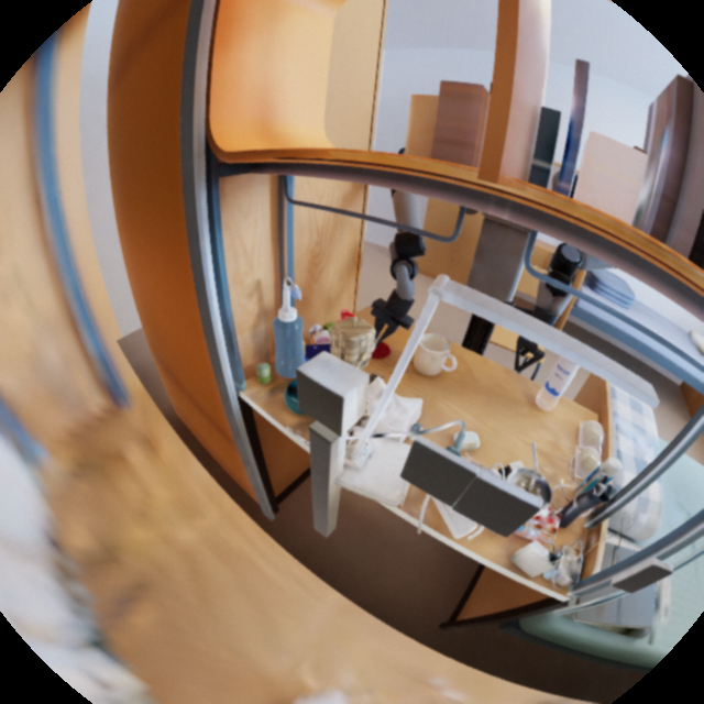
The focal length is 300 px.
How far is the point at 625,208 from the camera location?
16.8 centimetres

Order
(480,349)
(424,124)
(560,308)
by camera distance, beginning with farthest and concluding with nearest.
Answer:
(480,349) → (560,308) → (424,124)

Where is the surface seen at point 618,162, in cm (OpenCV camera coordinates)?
(23.5, -16.7, 15.2)

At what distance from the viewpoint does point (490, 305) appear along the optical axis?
27.3 centimetres

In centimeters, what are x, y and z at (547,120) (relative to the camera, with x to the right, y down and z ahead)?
(21.0, -24.9, 20.7)

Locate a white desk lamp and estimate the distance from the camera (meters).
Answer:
(376, 455), 0.542 meters

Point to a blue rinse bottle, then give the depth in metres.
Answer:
(295, 354), 0.677 metres

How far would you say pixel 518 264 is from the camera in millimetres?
825

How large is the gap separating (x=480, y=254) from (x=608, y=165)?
2.534ft

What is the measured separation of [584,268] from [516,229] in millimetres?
338

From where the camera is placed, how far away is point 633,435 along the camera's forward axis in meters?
0.63

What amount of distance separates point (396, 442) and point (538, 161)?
52.3 centimetres

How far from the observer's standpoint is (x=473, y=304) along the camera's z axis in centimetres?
27.1

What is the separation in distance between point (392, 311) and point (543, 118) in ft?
1.67

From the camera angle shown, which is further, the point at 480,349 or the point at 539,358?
the point at 480,349

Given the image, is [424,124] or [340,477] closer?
[424,124]

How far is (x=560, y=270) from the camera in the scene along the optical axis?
518 mm

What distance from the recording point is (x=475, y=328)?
45.65 inches

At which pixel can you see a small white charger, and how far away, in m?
(539, 561), 0.335 m

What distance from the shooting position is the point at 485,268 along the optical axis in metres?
0.90
